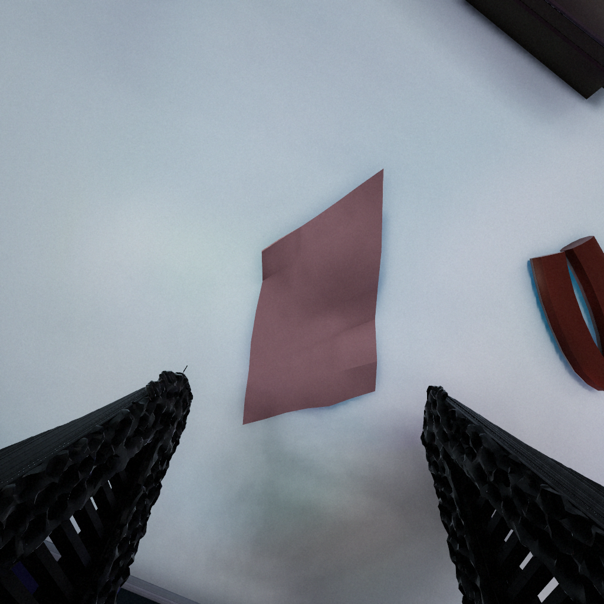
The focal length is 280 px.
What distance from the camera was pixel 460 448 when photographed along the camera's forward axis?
2.84 inches

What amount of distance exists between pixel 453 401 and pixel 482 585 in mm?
39

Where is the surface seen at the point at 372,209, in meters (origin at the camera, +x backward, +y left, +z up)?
(-0.130, -0.033, 0.043)

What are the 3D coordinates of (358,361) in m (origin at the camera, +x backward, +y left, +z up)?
(-0.143, -0.029, -0.030)

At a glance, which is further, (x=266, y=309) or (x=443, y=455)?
(x=266, y=309)

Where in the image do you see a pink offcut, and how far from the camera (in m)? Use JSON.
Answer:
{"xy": [335, 261], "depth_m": 0.134}

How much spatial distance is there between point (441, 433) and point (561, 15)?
7.53 inches

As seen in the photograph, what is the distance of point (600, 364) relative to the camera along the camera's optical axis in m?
0.14

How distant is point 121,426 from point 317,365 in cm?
9.6

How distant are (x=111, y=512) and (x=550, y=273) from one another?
19.6 cm

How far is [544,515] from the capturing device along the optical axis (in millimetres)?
48

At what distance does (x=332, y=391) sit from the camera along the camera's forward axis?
14.6 cm

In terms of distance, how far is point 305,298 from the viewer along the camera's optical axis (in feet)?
0.47

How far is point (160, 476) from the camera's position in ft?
0.27

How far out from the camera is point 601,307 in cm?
14.2

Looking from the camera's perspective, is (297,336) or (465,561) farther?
(297,336)

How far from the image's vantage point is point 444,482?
0.257ft

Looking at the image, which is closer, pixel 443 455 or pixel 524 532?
pixel 524 532
